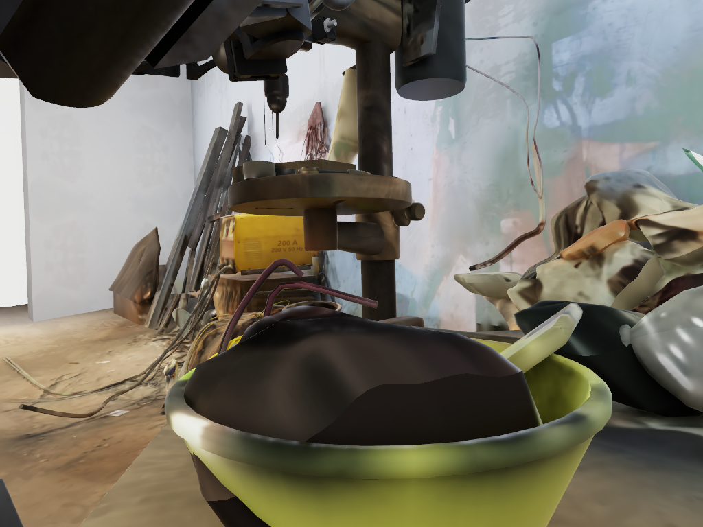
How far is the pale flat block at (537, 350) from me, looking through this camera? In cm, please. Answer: 21.0 cm
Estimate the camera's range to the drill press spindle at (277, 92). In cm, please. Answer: 102.3 cm
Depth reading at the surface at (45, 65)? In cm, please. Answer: 21.8 cm
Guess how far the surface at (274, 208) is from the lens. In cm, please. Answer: 95.9 cm
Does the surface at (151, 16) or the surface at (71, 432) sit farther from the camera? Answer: The surface at (71, 432)
